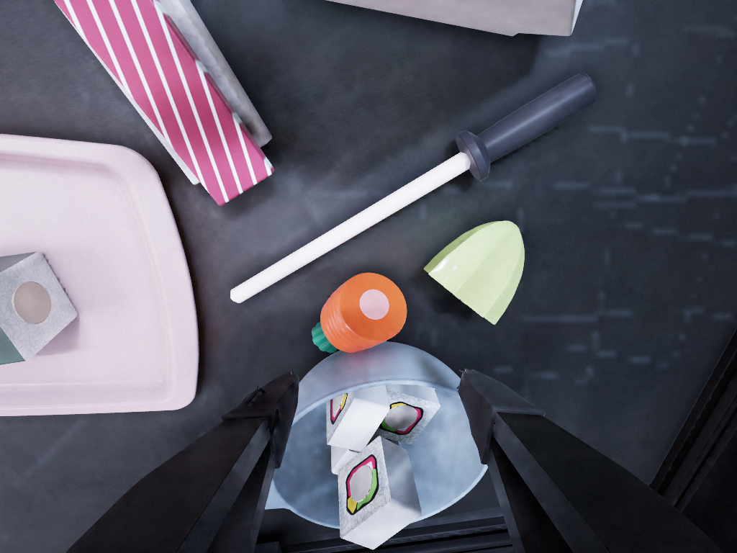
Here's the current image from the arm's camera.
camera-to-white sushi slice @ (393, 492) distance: 17.2 cm
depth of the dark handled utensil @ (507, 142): 15.2 cm
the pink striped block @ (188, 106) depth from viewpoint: 12.6 cm
